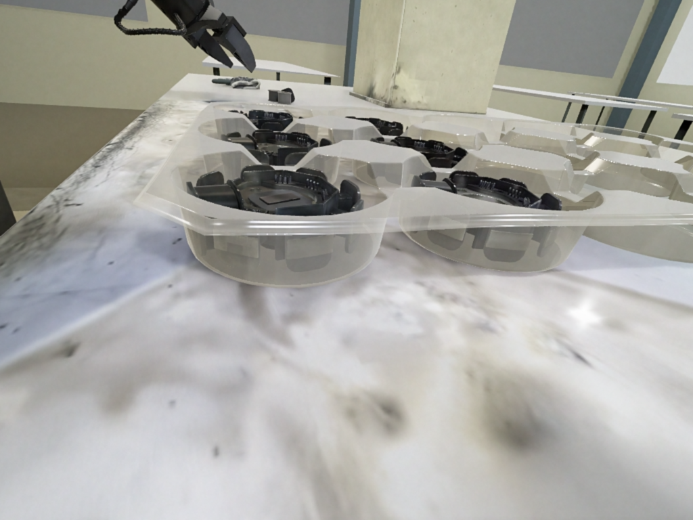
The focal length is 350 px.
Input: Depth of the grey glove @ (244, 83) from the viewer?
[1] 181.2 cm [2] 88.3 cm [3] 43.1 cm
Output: [2]
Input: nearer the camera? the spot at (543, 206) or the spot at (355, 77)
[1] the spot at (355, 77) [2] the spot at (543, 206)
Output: [2]
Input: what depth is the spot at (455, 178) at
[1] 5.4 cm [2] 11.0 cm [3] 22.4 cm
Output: [3]
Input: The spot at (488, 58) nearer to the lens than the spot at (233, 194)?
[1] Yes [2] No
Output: [2]
